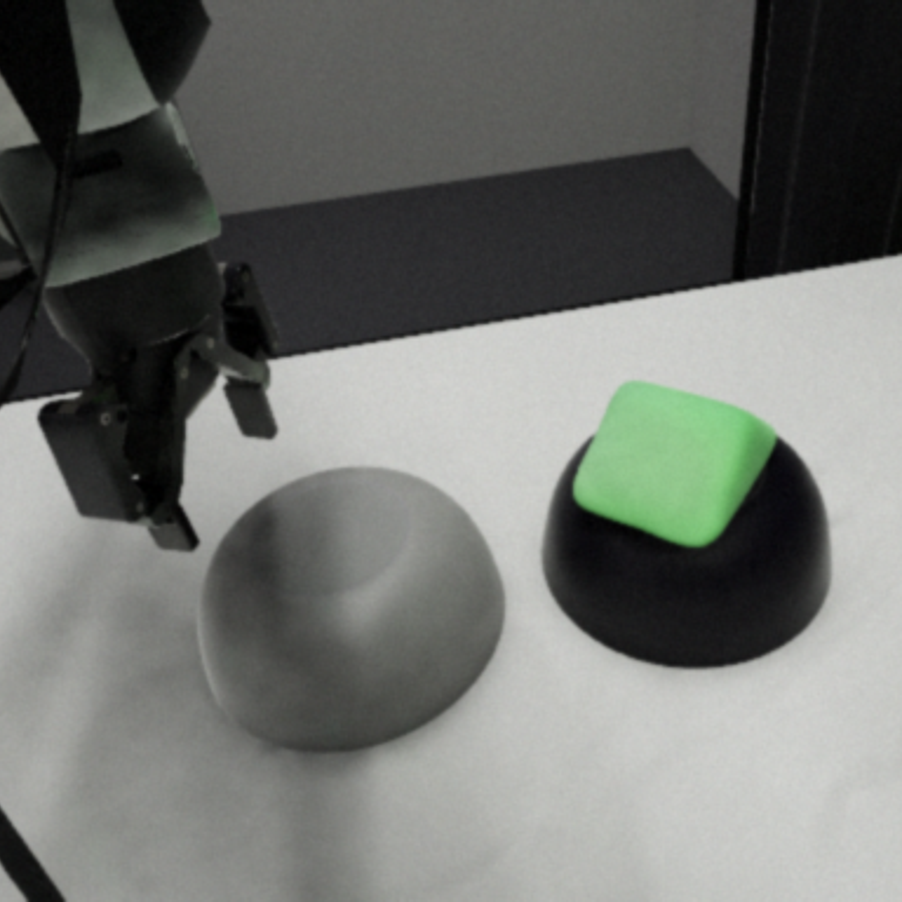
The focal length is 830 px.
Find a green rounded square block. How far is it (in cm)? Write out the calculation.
Position in the image: (684, 496)
Edges: (597, 434), (749, 490)
Size in pixels = √((749 - 597)² + (490 - 434)²) = 162 px
Real size ≈ 8.1 cm
Depth = focal length × real size / size in pixels = 830 × 8.1 / 162 = 41.5 cm
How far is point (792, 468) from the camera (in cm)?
45.0
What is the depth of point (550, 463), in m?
0.562
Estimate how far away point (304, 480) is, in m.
0.465
